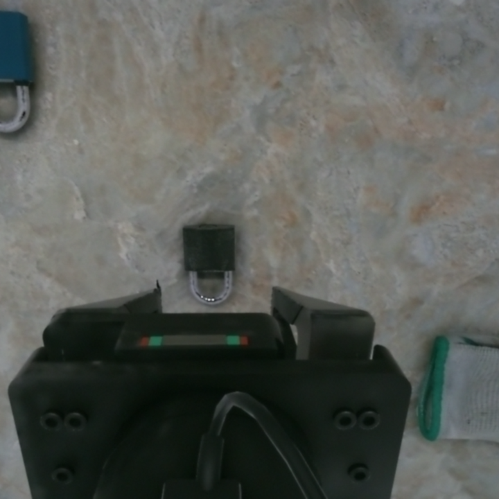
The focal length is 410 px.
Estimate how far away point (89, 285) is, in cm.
27.3
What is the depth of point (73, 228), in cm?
26.3
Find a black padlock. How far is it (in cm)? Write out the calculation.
Position in the image: (197, 240)
Edge pixels: (208, 224), (208, 304)
Size in pixels = 304 - 224 = 80 px
Physical size ≈ 5.1 cm
Distance = focal length · physical size / size in pixels = 410 · 5.1 / 80 = 26.1 cm
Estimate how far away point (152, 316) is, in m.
0.12
